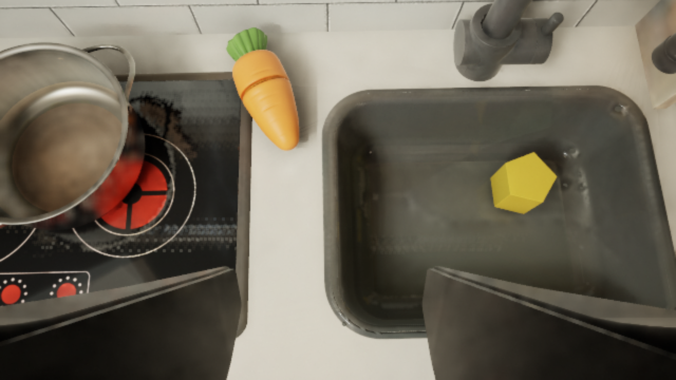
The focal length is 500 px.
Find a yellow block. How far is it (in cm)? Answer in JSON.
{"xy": [517, 183], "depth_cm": 38.2}
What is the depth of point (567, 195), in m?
0.421
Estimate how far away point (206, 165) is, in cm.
36.2
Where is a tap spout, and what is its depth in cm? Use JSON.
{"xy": [507, 11], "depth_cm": 31.1}
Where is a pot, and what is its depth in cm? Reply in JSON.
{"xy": [78, 139], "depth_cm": 36.5}
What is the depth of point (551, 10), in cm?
37.5
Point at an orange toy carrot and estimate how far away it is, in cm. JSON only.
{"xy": [279, 116], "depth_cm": 34.2}
